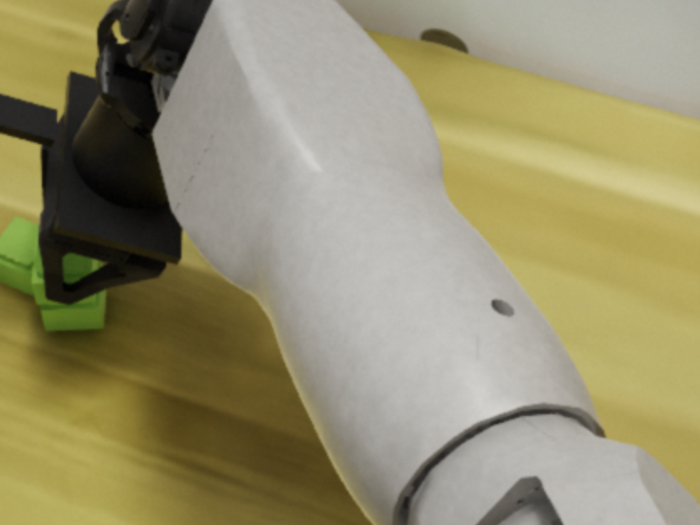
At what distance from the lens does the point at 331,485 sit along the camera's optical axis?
4.349ft

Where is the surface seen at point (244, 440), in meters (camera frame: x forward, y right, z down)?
(1.346, -0.055, 0.093)

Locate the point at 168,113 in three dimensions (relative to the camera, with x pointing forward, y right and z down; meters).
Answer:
(1.182, -0.083, -0.069)

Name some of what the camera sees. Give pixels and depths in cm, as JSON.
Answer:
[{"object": "light green square brick", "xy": [83, 317], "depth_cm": 138.9}]

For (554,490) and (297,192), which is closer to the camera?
(554,490)

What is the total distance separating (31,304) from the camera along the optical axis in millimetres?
1410

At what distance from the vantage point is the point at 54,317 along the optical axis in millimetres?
1389

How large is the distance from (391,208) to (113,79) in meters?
0.24

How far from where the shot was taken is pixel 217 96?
3.713 feet

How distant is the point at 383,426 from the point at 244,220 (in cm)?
14.7

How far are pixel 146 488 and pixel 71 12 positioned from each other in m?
0.35

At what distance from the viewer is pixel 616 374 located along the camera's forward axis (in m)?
1.36

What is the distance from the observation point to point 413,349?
1007mm

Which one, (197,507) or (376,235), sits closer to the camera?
(376,235)

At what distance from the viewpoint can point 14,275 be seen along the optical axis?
140.7cm

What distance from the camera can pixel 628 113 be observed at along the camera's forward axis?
1468 mm

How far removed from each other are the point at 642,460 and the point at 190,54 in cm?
32.0

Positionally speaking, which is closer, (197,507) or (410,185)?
(410,185)
